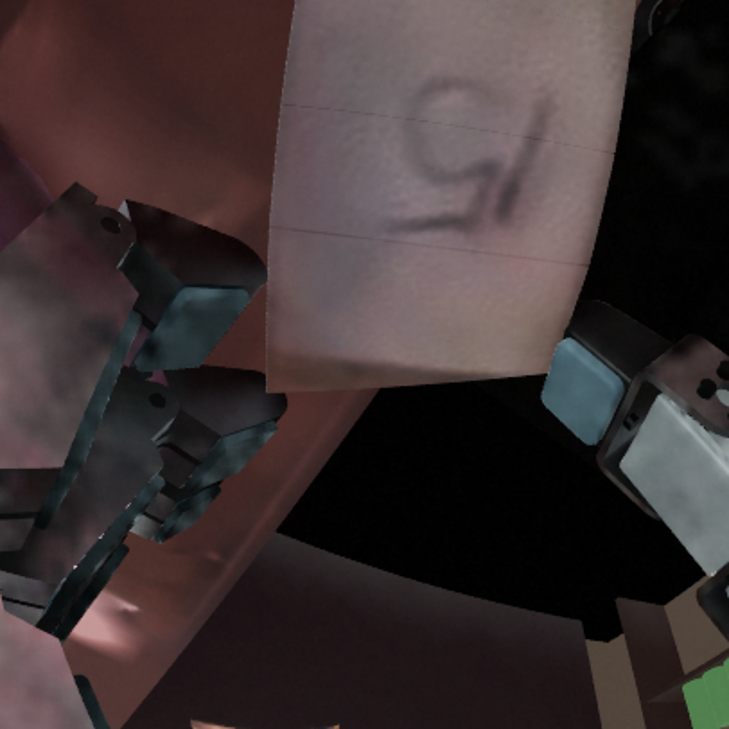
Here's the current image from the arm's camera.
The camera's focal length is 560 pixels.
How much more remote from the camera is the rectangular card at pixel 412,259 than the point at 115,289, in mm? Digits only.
29
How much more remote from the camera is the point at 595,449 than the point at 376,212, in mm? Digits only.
612
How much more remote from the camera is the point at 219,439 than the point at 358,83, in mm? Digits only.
31
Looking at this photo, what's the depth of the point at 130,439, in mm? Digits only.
101
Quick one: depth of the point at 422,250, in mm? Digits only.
105
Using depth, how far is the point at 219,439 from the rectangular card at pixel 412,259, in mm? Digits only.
56
